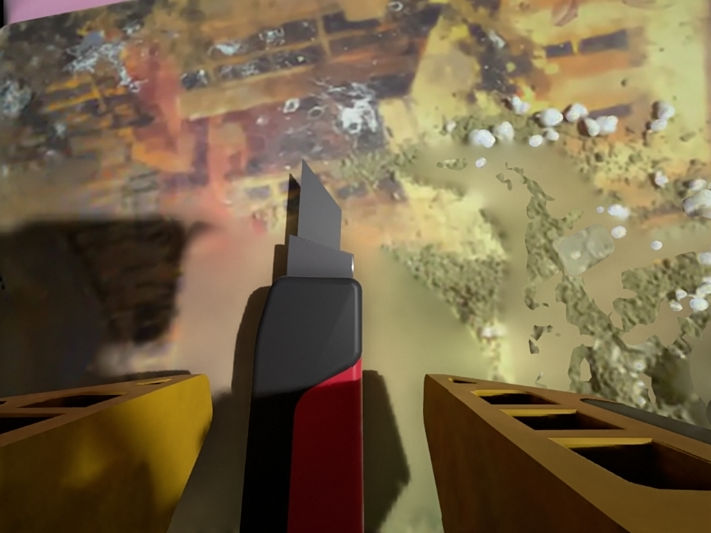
Question: Nearer to camera: the red utility knife seen at column 321, row 475, or the surface at column 14, row 379?
Answer: The red utility knife seen at column 321, row 475.

Question: Need depth of the surface at column 328, row 272 from the camera. (in mm)
Answer: 89 millimeters.

Question: What's the distance between the surface at column 328, row 272 and the red utility knife seen at column 321, row 475, in mm?
Answer: 55 millimeters.

